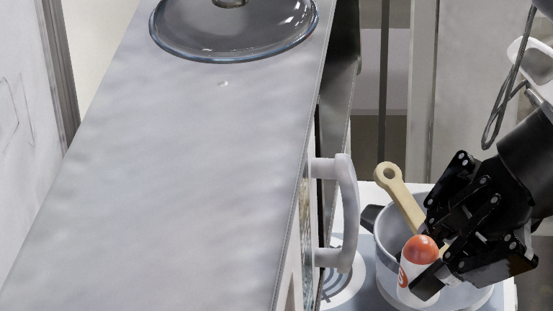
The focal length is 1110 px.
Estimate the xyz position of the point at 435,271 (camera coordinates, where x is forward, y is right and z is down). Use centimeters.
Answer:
(88.5, 12.8, 9.3)

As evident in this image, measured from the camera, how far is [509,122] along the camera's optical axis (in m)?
1.518

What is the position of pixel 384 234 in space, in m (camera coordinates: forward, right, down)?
(1.119, 0.110, 0.080)

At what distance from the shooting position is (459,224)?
0.911 m

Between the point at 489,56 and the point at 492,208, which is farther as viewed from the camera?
the point at 489,56

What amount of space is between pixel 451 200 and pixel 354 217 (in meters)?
0.184

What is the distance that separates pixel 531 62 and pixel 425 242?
16.7 cm

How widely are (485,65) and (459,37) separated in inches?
2.20

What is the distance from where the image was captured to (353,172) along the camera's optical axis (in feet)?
2.412

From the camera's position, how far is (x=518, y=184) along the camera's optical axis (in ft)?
2.840

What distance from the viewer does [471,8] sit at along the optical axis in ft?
4.659

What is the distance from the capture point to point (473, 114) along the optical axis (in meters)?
1.516

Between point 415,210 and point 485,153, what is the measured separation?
1.575 ft

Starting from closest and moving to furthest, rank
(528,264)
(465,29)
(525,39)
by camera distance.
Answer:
(525,39)
(528,264)
(465,29)

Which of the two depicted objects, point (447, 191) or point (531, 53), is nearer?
point (531, 53)

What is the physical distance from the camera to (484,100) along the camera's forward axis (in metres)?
1.501

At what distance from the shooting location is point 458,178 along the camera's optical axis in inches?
36.88
